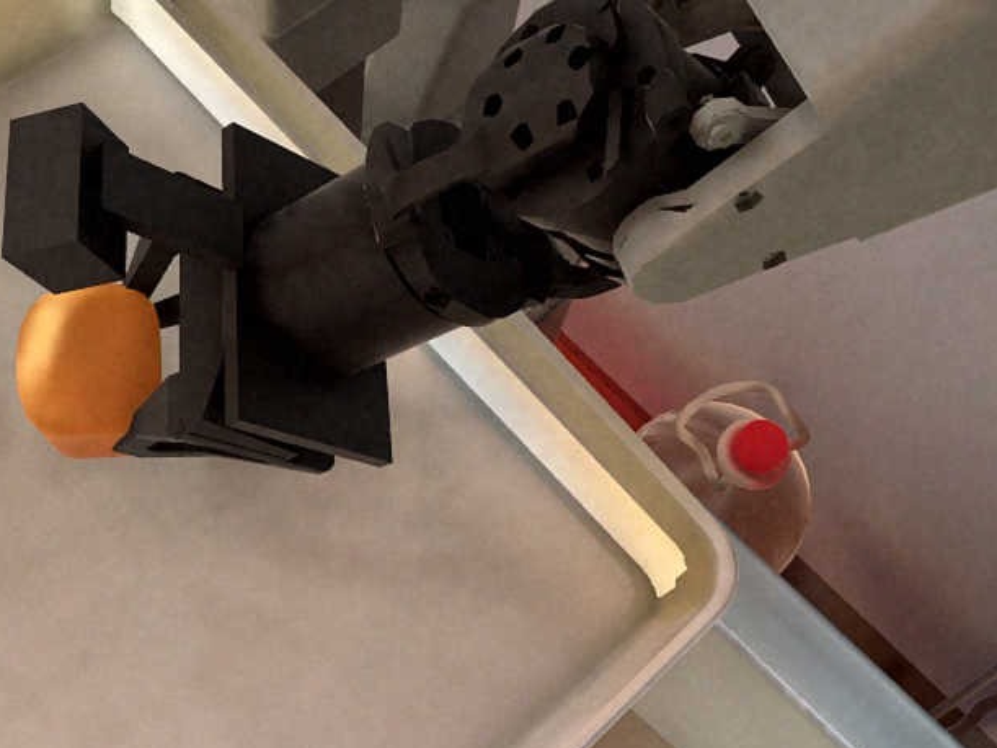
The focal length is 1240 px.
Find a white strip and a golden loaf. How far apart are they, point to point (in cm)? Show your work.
White strip: pixel (588, 477), depth ≈ 50.2 cm
Golden loaf: pixel (72, 337), depth ≈ 41.8 cm
Offset across the image ≈ 18.9 cm
Depth offset = 50.2 − 41.8 = 8.4 cm
Total distance = √(offset across the image² + depth offset²) = √(18.9² + 8.4²) = 20.7 cm
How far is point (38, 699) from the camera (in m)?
0.46
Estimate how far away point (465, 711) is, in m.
0.48
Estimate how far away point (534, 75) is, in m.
0.30
